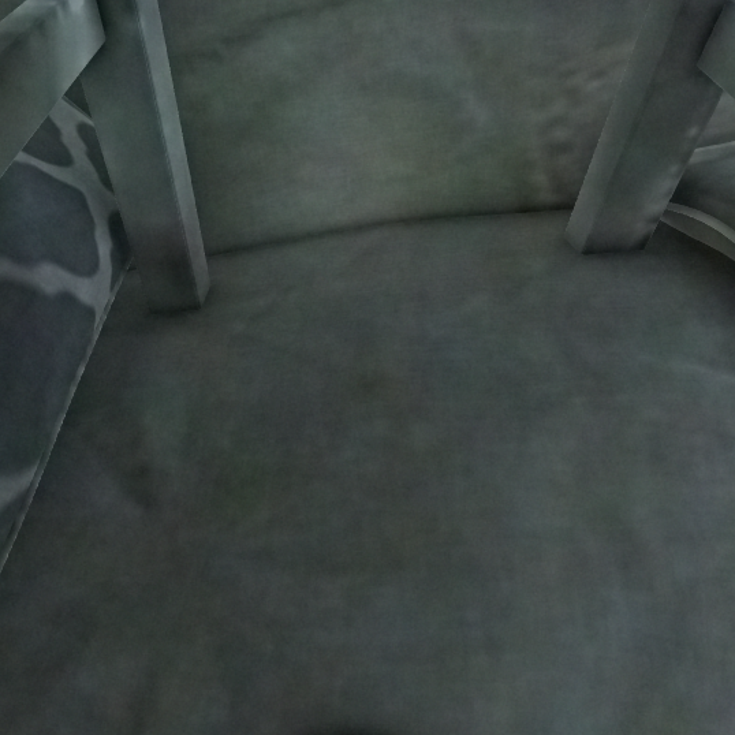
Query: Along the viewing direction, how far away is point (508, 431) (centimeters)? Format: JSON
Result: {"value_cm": 20.2}
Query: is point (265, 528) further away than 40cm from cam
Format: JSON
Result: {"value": false}
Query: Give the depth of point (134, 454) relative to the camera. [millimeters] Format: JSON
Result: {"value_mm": 231}
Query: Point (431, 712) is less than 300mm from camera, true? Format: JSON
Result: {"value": true}
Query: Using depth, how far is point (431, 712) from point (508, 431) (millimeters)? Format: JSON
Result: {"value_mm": 92}
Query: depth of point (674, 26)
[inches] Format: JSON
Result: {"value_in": 8.9}
